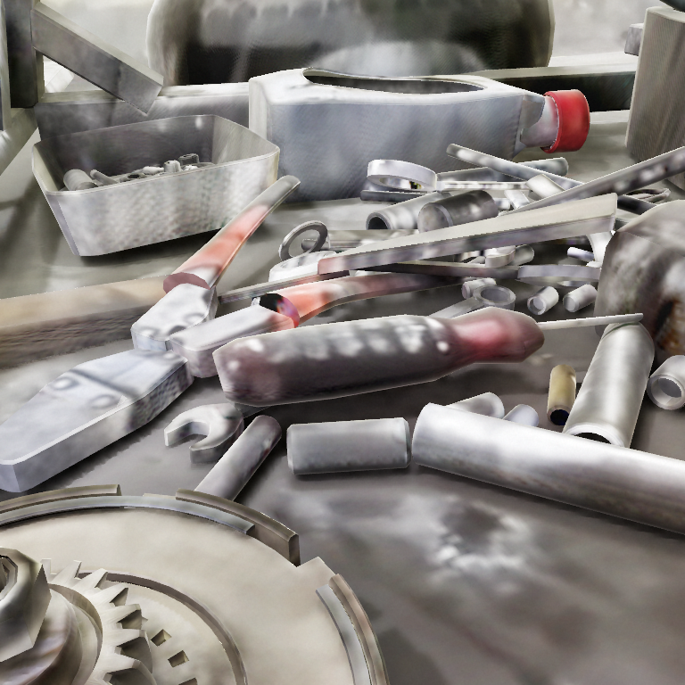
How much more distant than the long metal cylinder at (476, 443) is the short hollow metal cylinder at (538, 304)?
114 mm
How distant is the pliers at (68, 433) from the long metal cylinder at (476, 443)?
128 mm
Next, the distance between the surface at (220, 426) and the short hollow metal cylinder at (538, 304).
162 mm
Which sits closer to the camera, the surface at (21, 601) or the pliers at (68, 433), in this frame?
the surface at (21, 601)
